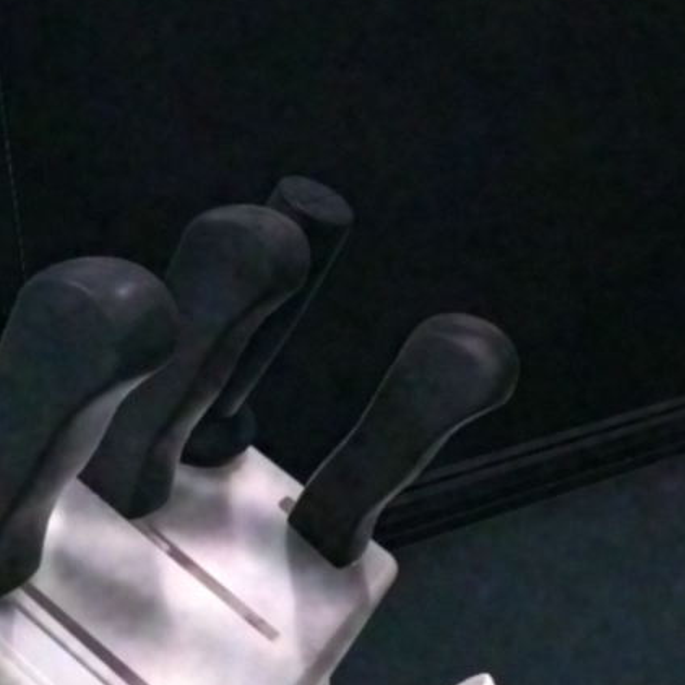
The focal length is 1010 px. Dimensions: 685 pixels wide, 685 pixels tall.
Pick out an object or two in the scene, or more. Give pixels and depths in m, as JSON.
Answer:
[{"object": "black-handled knife", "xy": [57, 414], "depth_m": 0.135}, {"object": "toy paring knife", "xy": [437, 359], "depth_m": 0.166}]

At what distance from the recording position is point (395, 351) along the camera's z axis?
0.42m

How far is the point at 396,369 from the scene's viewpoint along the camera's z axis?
0.17 meters

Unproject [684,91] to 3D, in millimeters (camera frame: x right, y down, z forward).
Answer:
(158, -116, 443)

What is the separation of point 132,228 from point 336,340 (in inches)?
3.58

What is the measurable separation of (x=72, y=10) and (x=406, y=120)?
0.418 ft

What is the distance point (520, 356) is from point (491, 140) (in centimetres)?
9.8

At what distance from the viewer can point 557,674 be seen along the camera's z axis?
327mm

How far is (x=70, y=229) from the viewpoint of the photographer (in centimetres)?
35.3

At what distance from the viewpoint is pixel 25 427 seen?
138 millimetres

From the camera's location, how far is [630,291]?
1.509ft

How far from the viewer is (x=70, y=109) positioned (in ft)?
1.12

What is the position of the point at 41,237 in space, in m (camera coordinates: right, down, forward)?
(-0.098, -0.036, 0.350)

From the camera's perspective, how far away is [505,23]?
1.304 ft
